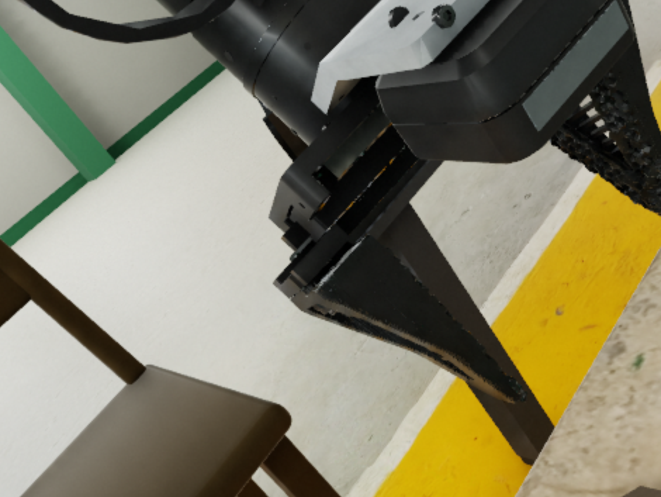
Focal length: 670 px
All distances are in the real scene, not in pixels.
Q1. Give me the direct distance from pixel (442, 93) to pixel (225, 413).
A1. about 21.4 inches

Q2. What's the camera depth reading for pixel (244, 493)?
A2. about 37.5 inches

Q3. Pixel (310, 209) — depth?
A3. about 7.3 inches

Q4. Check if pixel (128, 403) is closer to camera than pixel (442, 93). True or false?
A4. false

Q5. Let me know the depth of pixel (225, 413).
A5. about 24.7 inches

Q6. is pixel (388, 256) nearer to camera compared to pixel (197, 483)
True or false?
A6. true

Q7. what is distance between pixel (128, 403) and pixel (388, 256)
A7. about 26.6 inches

